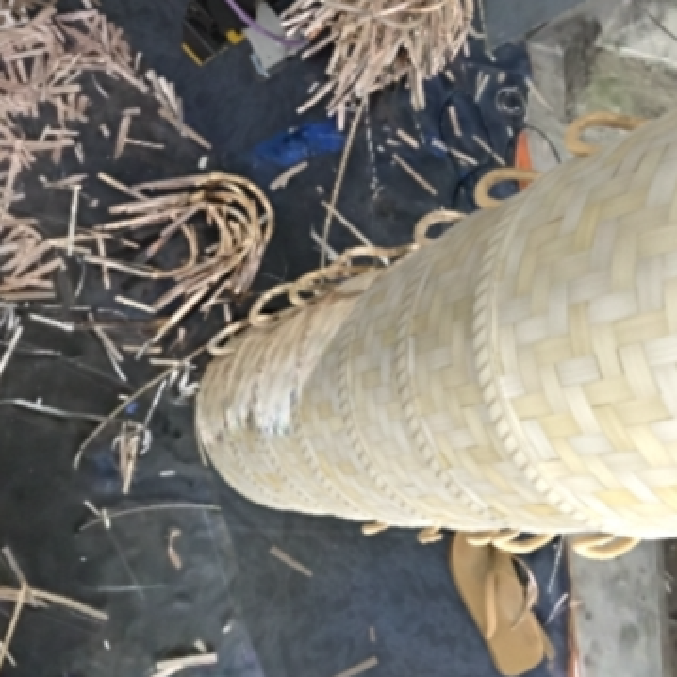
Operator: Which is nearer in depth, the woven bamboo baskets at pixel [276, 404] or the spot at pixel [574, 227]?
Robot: spot at pixel [574, 227]
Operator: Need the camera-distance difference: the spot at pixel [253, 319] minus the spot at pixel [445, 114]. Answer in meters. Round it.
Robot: -0.5
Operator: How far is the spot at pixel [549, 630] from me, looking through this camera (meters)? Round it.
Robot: 1.4
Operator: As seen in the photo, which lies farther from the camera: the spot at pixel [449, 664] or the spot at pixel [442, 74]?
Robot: spot at pixel [442, 74]
